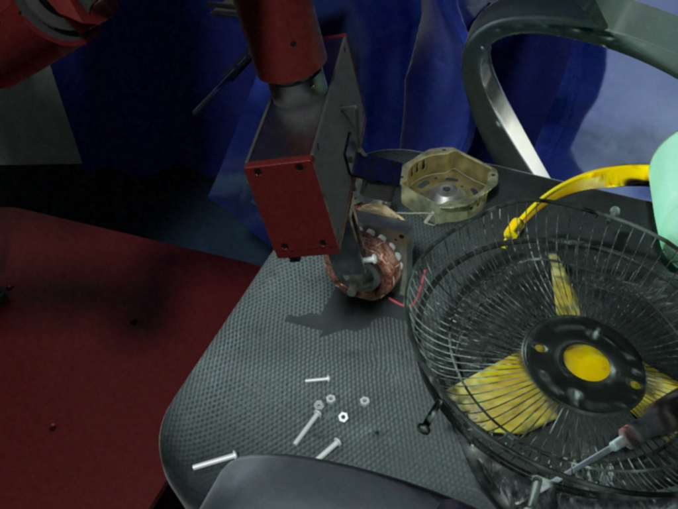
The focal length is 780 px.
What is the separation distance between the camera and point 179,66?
1769mm

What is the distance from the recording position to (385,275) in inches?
27.40

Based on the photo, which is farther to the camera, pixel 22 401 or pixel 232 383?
pixel 22 401

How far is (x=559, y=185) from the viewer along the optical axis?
82.1cm

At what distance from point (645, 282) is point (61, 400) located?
750mm

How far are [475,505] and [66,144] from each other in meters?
1.696

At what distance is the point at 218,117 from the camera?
1.865m

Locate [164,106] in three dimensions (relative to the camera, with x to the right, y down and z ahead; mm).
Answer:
(-424, -360, 1886)

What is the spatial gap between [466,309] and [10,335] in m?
0.731

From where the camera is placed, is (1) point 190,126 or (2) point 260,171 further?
(1) point 190,126

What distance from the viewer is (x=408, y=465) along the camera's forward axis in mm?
603

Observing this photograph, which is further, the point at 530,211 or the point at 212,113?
the point at 212,113

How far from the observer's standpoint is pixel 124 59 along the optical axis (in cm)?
176.7

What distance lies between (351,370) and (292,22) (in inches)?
12.73

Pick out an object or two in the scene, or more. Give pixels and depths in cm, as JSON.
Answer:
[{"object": "metal housing", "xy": [476, 174], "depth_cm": 85.8}, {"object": "fan component", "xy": [610, 401], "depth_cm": 60.8}, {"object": "yellow curved band", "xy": [581, 180], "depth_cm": 83.4}, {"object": "screwdriver", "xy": [645, 428], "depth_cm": 56.6}]

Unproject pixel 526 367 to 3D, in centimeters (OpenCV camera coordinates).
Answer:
(15.1, 9.1, 62.2)

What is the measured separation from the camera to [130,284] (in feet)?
3.945

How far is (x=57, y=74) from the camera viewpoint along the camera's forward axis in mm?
1816
